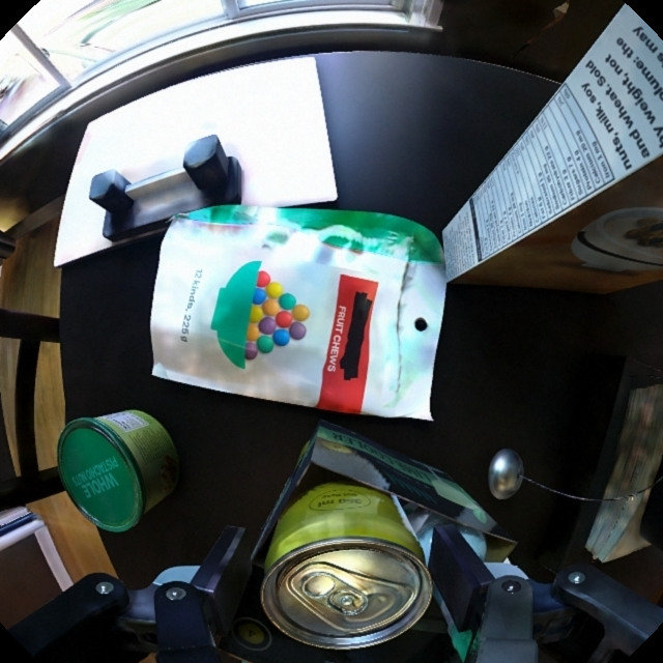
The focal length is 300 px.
Q1. Now find how far the white package at (340,336) is from the green lid at (85,457).
[a] 66 centimetres
[b] 118 centimetres
[c] 20 centimetres
[d] 37 centimetres
A1. [c]

Q2. i need the depth for the white package at (340,336)
[a] 162 centimetres
[b] 20 centimetres
[c] 81 centimetres
[d] 41 centimetres
A2. [b]

Q3. What's the camera's distance to the green lid at (85,457)?
[a] 15 centimetres
[b] 8 centimetres
A3. [a]

Q4. Check if the point at (412,318) is closer to camera than the chair at (38,489).
[a] No
[b] Yes
A4. [b]

Q5. Is the point at (457,419) more than 13 centimetres from where the picture was taken?
[a] Yes
[b] No
A5. [a]

